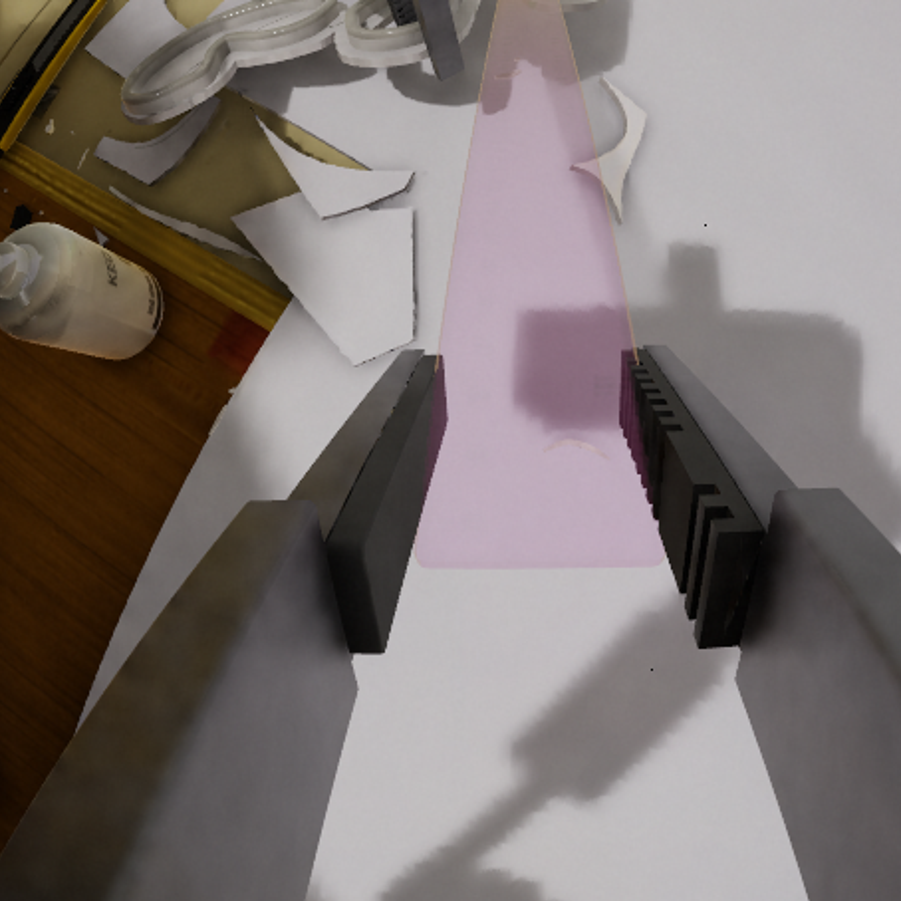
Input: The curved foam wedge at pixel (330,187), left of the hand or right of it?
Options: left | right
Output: left
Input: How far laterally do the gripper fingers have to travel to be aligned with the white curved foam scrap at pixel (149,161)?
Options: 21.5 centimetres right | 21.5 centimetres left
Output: 21.5 centimetres left
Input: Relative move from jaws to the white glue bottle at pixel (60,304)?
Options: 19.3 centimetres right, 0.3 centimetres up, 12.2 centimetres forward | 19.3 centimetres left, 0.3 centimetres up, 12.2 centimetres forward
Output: 19.3 centimetres left, 0.3 centimetres up, 12.2 centimetres forward
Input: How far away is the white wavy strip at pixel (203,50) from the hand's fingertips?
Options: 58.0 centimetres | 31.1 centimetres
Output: 31.1 centimetres
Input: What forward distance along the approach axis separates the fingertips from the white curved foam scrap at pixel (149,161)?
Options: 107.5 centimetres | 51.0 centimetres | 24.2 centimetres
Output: 24.2 centimetres
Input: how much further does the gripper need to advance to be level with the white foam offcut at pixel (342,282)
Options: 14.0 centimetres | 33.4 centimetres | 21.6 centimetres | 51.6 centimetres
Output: 21.6 centimetres
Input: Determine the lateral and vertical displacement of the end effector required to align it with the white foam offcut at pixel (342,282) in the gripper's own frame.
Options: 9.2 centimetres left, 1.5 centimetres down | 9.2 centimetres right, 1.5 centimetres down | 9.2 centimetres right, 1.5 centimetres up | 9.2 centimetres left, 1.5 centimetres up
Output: 9.2 centimetres left, 1.5 centimetres down
